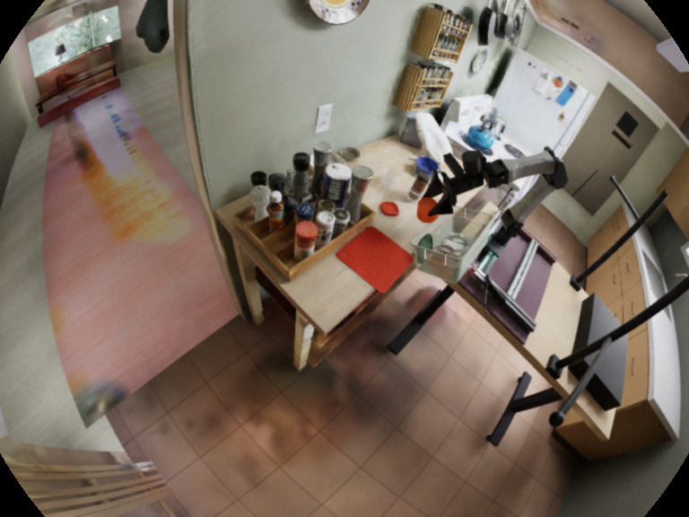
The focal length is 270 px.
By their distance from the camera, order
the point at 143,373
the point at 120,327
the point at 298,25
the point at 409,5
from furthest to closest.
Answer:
the point at 120,327 > the point at 143,373 > the point at 409,5 > the point at 298,25

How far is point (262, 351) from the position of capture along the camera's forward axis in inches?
56.89

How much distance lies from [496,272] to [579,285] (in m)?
0.571

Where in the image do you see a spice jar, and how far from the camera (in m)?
(308, 247), 0.701 m

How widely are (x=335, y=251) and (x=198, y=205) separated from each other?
1.717 m

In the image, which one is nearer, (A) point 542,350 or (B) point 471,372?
(A) point 542,350

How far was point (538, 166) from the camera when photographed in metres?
0.668

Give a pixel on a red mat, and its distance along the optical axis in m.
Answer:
[365,253], 0.824 m

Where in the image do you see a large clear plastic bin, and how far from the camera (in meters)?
(473, 232), 1.003 meters

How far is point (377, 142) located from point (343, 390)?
1330 millimetres

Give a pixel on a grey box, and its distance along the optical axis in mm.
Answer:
(406, 134), 1262 mm

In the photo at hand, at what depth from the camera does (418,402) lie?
4.632 ft

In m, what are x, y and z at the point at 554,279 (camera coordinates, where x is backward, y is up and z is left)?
(-1.018, -0.099, -0.992)

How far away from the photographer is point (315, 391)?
136.6 cm

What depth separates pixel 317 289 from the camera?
0.726m

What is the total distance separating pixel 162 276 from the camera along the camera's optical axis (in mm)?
1571

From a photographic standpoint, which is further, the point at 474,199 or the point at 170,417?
the point at 474,199

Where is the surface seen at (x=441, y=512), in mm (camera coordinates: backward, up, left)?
(-997, -1446, -553)

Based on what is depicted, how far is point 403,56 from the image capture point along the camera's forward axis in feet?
3.075

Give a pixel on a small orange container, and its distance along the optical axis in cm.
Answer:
(425, 206), 82.1 cm

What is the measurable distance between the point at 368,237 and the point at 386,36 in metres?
0.782

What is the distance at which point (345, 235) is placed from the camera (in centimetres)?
80.3
